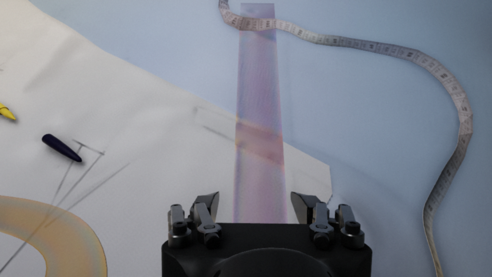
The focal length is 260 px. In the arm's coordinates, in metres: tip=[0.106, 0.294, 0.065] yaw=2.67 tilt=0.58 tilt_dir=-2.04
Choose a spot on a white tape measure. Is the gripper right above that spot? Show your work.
White tape measure: at (467, 119)
Going straight down, the gripper lands at: (254, 200)
Offset right in the image ≈ 0.248 m
Offset up in the image ≈ 0.093 m
Image right, in the arm's axes = (cos(yaw), sin(yaw)) = (cos(2.67), sin(2.67)) = (-0.891, 0.454)
Image up, in the arm's axes = (-sin(yaw), cos(yaw)) = (-0.454, -0.891)
Move = offset right · image right + offset up · image up = 0.248 · (-0.891, 0.454) + 0.093 · (-0.454, -0.891) = (-0.263, 0.030) m
Target = tip + move = (0.106, 0.294) + (-0.263, 0.030) = (-0.157, 0.324) m
Length of the move = √((-0.263)² + 0.030²) = 0.265 m
Lined up (within 0.02 m)? 0.265 ≥ 0.02, so no
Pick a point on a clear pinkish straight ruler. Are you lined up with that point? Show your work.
Clear pinkish straight ruler: at (255, 79)
Going straight down, the gripper lands at: (254, 200)
Offset right in the image ≈ 0.005 m
Offset up in the image ≈ 0.154 m
Image right, in the arm's axes = (cos(yaw), sin(yaw)) = (cos(2.67), sin(2.67)) = (-0.891, 0.454)
Image up, in the arm's axes = (-sin(yaw), cos(yaw)) = (-0.454, -0.891)
Move = offset right · image right + offset up · image up = 0.005 · (-0.891, 0.454) + 0.154 · (-0.454, -0.891) = (-0.074, -0.135) m
Target = tip + move = (0.106, 0.294) + (-0.074, -0.135) = (0.032, 0.159) m
Length of the move = √((-0.074)² + (-0.135)²) = 0.154 m
Lined up (within 0.02 m)? 0.154 ≥ 0.02, so no
